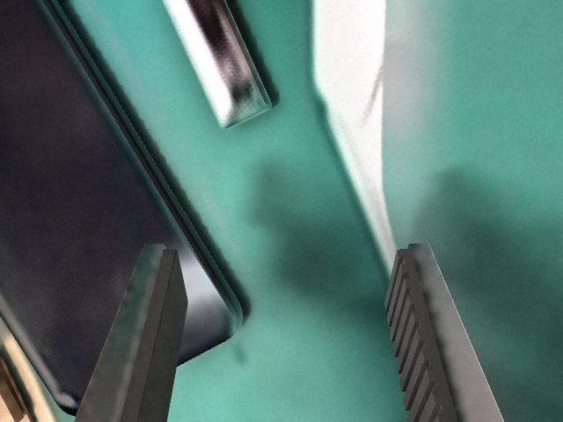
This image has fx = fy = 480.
Determine whether the shiny silver bar seen at [229, 87] is positioned at a distance of less than 200 mm from the camera. Write 1 for yes and 0 for no.
=> 1
Say the depth of the beige board seen at [6, 376]. (in mm)
=> 178
The spot at [398, 307] or the spot at [223, 94]: which one is farther away from the camera?
=> spot at [223, 94]
Judge whether the spot at [76, 77] lies more than 300 mm away from the camera. Write 1 for yes and 0 for no.
=> 0
